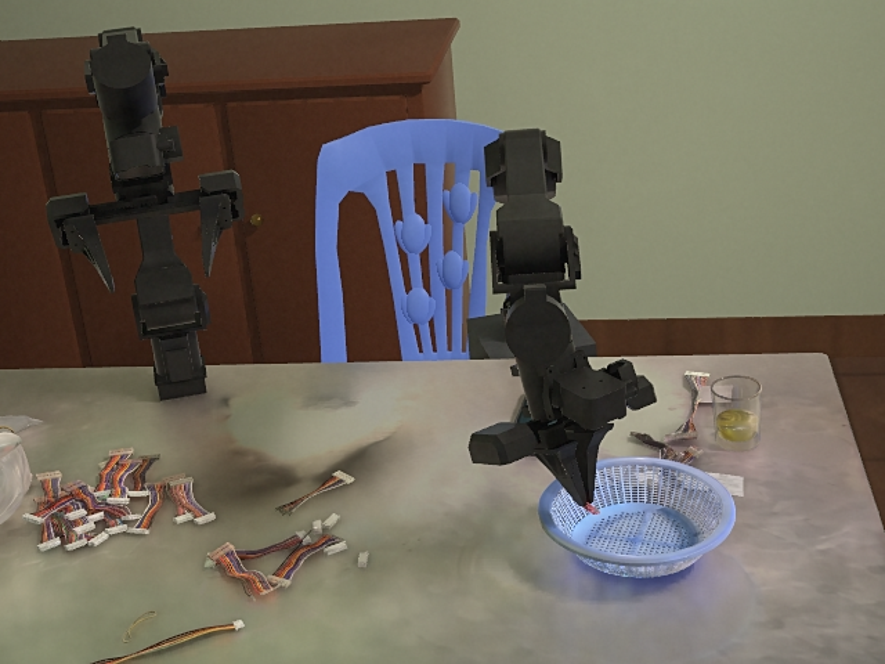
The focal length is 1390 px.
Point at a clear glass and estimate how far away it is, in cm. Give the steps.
Location: (739, 418)
Opposite edges: (736, 375), (736, 450)
Span in pixels = 450 - 375 = 75 px
True span ~ 8.4 cm
Distance from the camera = focal length * true span / span in pixels = 1390 * 8.4 / 75 = 155.7 cm
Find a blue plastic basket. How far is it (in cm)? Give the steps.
Location: (602, 559)
Opposite edges: (538, 517), (735, 517)
Span in pixels = 735 - 538 = 197 px
True span ~ 18.8 cm
Distance from the camera = focal length * true span / span in pixels = 1390 * 18.8 / 197 = 132.6 cm
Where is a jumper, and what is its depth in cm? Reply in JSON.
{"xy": [108, 506], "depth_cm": 150.6}
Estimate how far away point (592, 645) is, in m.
1.240
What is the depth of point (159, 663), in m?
1.265
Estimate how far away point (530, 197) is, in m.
1.334
